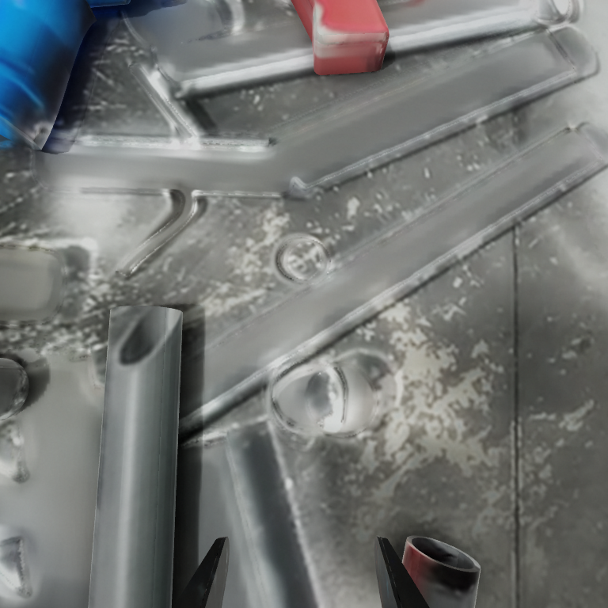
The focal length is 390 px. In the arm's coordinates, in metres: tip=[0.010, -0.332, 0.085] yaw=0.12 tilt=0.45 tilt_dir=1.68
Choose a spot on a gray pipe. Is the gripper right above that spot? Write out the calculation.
Gray pipe: pixel (138, 339)
Spot straight below the gripper: (302, 478)
Error right in the picture ~ -0.050 m
Error up in the picture ~ 0.045 m
Picture right, in the arm's axes = (cos(yaw), sin(yaw)) = (cos(0.12), sin(0.12)) = (0.993, 0.120)
Picture up, in the arm's axes = (-sin(yaw), cos(yaw)) = (-0.120, 0.993)
Move = error right * picture right + error up * picture up = -0.050 * (0.993, 0.120) + 0.045 * (-0.120, 0.993) = (-0.055, 0.039) m
Target = tip + move = (0.010, -0.332) + (-0.055, 0.039) = (-0.045, -0.293) m
Distance to move = sqrt((-0.055)**2 + 0.039**2) = 0.067 m
Lined up (within 0.02 m)? 0.067 >= 0.02, so no
